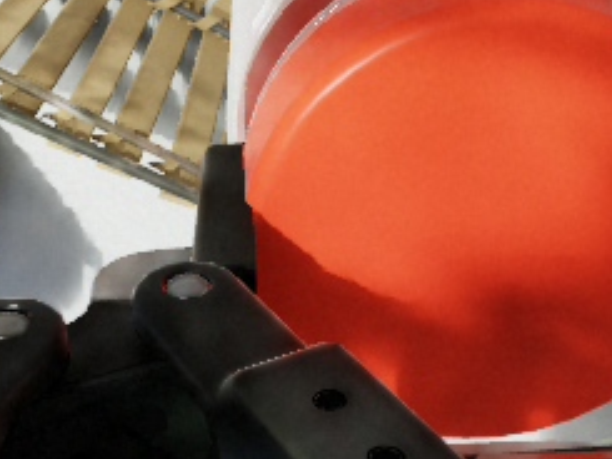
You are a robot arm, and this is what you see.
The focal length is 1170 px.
**Question:** Where along the depth axis is the point at <278, 108>, counting from the camera? Answer in centimeters. No need to be exact.
**Answer:** 14

**Question:** camera to the point at <603, 148> distance pls
Answer in centimeters. No need to be exact.
**Answer:** 14

**Question:** Is the point at <78, 208> nearer the camera than the point at <241, 318>, or is it the reverse?
**Answer:** point at <241, 318>

**Question:** which one closer to camera, the point at <388, 153> or the point at <340, 385>?
**Answer:** point at <340, 385>

**Question:** Quick one: depth of the point at <58, 445>? Answer in centimeters. No need to be exact.
**Answer:** 12

